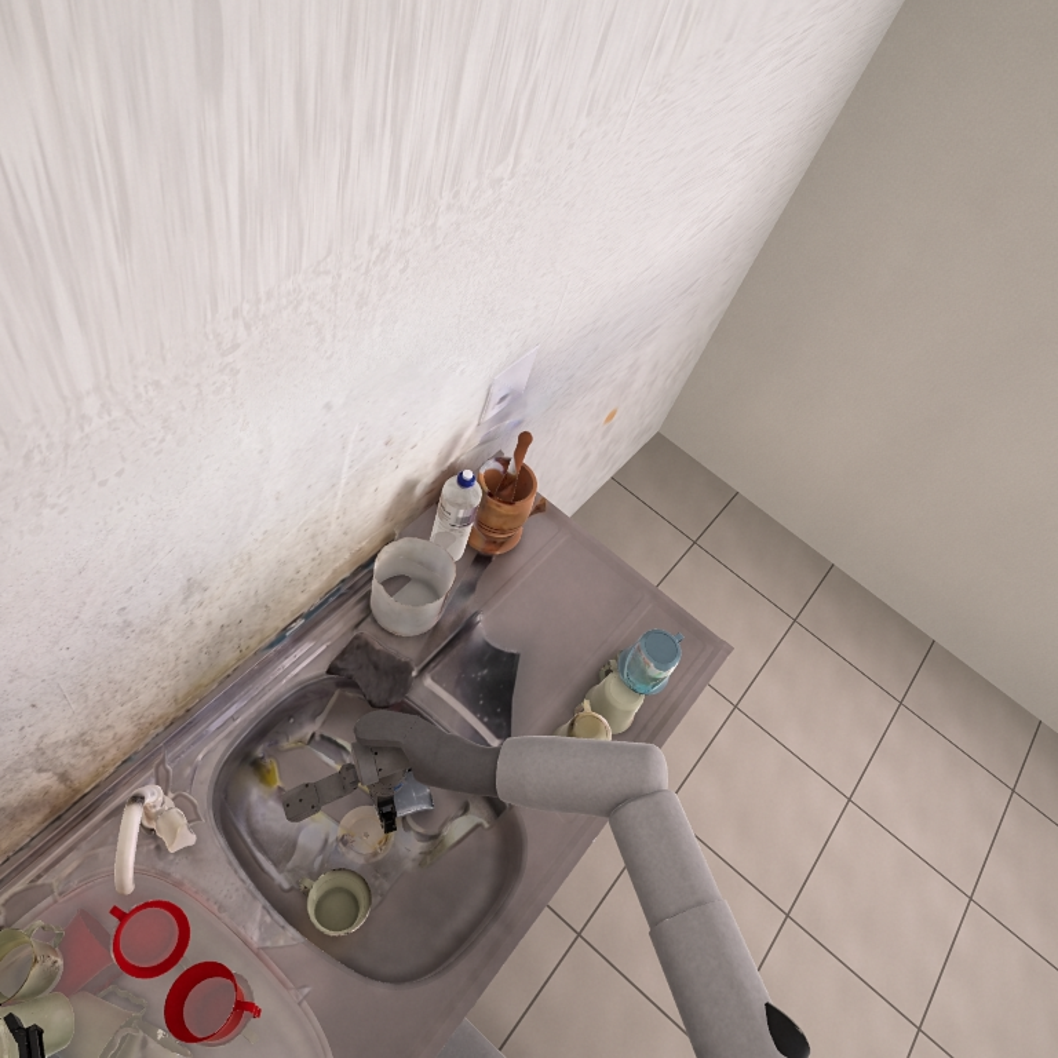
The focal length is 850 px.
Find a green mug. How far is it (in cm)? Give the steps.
Pixel: (343, 908)
Edges: (307, 909), (371, 894)
Size in pixels = sqrt((371 - 307)^2 + (909 - 894)^2) = 66 px
Physical size ≈ 8.9 cm
Depth = focal length * physical size / size in pixels = 850 * 8.9 / 66 = 114.6 cm
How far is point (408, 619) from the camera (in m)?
1.345
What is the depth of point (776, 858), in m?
2.270
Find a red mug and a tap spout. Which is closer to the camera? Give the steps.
Red mug: pixel (181, 1029), depth ≈ 104.1 cm
Tap spout: pixel (120, 871), depth ≈ 93.8 cm
Depths: 93.8 < 104.1
Closer: tap spout
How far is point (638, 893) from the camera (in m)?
0.908
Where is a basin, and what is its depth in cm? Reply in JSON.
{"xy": [289, 985], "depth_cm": 110.2}
